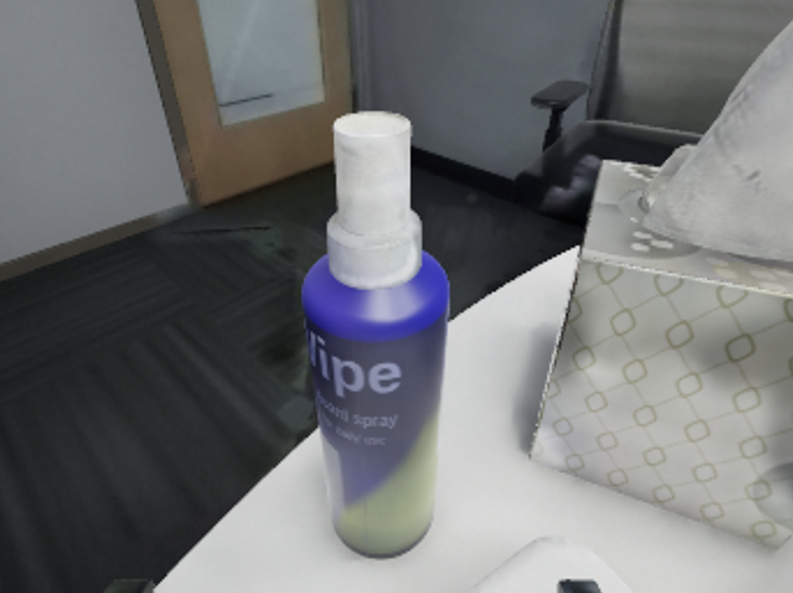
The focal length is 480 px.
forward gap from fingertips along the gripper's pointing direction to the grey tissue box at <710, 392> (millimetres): 91
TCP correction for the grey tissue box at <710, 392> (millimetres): 132 right, 1 up
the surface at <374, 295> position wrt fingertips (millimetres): 0 right, 49 up, 52 forward
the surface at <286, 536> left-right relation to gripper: left
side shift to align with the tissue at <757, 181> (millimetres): 137 right
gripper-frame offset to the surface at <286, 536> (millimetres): 45 left, 79 down, 113 forward
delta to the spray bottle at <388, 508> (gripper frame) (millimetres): 4 right, 45 down, 85 forward
